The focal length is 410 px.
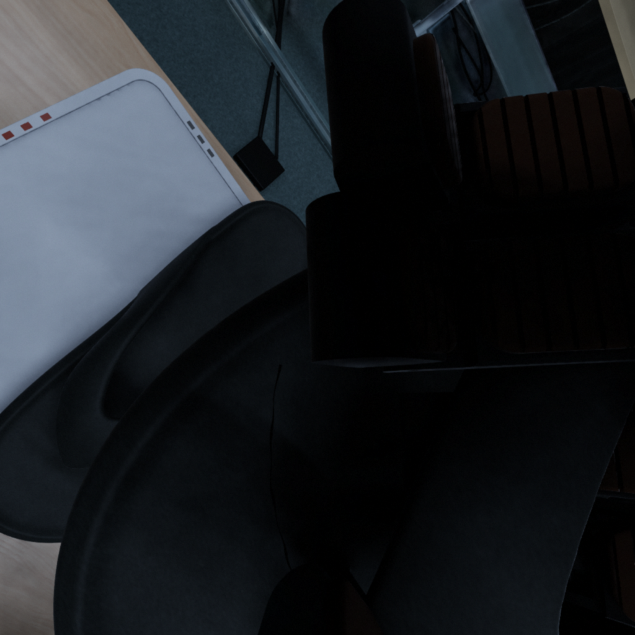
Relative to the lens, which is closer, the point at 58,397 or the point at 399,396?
the point at 399,396

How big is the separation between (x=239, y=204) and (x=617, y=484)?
1.035ft

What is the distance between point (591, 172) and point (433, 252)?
0.032 metres

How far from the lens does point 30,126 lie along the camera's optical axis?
0.261 metres

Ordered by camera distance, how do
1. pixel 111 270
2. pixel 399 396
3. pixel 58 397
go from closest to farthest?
pixel 399 396 → pixel 58 397 → pixel 111 270

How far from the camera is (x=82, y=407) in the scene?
0.737 feet

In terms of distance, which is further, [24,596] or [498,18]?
[498,18]

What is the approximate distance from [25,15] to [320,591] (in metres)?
0.561

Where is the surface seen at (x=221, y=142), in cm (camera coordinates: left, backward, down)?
(26.5, -112.3, -48.5)

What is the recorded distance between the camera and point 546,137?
0.065m

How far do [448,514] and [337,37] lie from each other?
74 mm

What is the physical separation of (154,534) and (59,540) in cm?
22.5

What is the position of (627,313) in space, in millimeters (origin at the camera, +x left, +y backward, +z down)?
(-46, -60, -1)

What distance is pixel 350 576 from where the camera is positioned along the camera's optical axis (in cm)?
9.8

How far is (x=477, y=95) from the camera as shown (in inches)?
67.03

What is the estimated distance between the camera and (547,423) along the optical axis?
7.0cm

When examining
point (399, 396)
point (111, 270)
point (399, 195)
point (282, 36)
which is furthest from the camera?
point (282, 36)

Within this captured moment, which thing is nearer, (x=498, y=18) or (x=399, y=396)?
(x=399, y=396)

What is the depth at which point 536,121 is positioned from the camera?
0.065 m

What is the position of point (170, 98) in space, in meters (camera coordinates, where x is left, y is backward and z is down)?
(0.112, -0.307, -0.166)

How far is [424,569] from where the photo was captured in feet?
0.233

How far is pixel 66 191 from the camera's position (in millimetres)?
272

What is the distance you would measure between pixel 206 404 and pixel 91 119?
0.280 meters
